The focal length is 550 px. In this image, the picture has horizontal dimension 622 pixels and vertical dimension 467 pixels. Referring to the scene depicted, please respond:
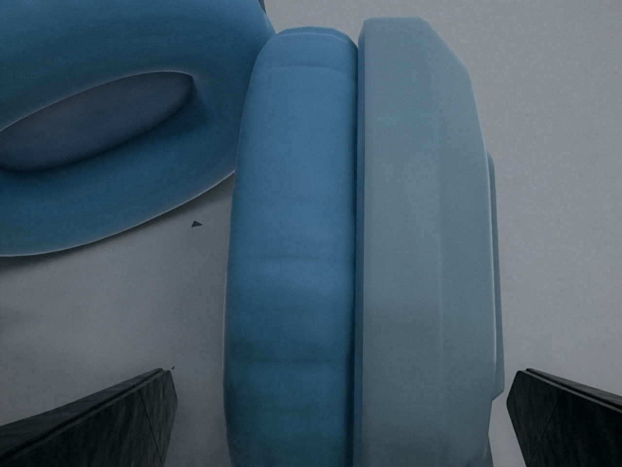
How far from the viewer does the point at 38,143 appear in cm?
14.6

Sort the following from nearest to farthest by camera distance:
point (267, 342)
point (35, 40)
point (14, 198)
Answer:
point (267, 342)
point (35, 40)
point (14, 198)

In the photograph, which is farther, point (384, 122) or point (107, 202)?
point (107, 202)

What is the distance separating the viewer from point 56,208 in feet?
0.498

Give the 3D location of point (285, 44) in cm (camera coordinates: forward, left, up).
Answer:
(10.0, 0.5, 3.4)

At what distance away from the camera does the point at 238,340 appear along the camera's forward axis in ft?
0.261

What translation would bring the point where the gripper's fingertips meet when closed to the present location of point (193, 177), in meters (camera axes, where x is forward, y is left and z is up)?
(0.056, 0.041, 0.041)

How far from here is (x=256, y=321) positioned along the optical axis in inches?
3.09

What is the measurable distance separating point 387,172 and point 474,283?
0.021 m

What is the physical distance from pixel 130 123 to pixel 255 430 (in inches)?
4.19

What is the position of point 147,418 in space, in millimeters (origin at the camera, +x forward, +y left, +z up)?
(96, 29, -32)

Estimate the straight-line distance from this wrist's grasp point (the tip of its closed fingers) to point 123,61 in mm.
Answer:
76

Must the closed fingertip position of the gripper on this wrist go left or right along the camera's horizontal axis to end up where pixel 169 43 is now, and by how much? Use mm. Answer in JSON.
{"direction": "left", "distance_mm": 36}

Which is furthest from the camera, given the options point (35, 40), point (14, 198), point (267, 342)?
point (14, 198)

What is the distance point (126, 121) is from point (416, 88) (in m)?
0.096

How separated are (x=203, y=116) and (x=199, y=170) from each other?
1.7 centimetres

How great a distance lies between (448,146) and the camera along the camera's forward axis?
84mm

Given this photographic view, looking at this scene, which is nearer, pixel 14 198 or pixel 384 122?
pixel 384 122

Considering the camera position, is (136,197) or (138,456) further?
(136,197)

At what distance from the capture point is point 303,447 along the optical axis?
3.13 inches

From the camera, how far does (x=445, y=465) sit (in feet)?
0.256

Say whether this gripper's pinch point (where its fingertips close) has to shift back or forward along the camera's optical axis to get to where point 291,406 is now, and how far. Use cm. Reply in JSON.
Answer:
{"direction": "back", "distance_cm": 3.0}

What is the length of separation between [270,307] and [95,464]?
0.105 ft

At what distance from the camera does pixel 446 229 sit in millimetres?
80

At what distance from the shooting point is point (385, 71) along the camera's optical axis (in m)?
0.092

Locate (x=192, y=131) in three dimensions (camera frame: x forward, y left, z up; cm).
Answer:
(15.6, 3.4, 2.9)
